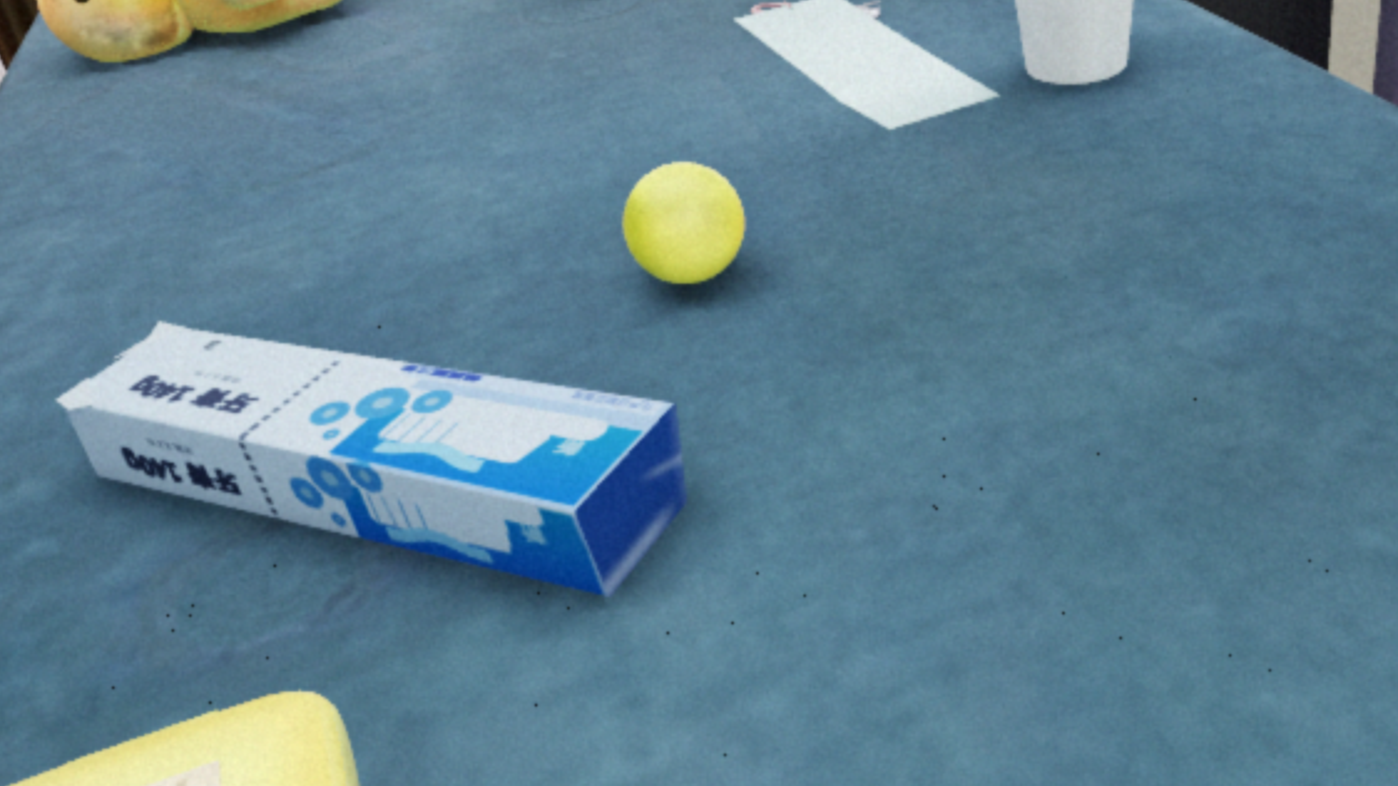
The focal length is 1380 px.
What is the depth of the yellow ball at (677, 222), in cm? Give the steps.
Real size: about 5.0 cm
Edges: (622, 222), (743, 222)
Size in the image = 743 - 622 = 121 px
Depth = focal length * real size / size in the image = 1380 * 5.0 / 121 = 57.0 cm
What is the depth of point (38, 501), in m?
0.51
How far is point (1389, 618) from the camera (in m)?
0.38
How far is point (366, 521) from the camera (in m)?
0.46
